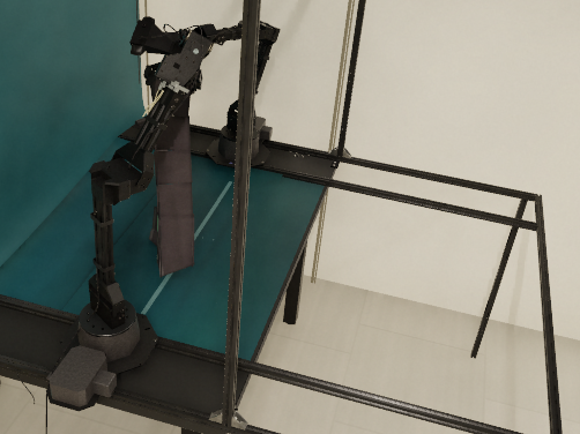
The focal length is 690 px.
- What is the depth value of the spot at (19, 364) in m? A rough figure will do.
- About 1.5 metres
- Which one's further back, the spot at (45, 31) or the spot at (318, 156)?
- The spot at (318, 156)
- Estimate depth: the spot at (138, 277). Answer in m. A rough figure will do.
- About 1.8 metres
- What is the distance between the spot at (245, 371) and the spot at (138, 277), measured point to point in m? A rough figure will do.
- About 0.4 metres
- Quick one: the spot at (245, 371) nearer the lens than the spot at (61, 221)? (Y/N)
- Y
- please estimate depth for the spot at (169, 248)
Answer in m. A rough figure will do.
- About 1.7 metres
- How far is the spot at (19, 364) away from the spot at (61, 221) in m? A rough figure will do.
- About 0.6 metres
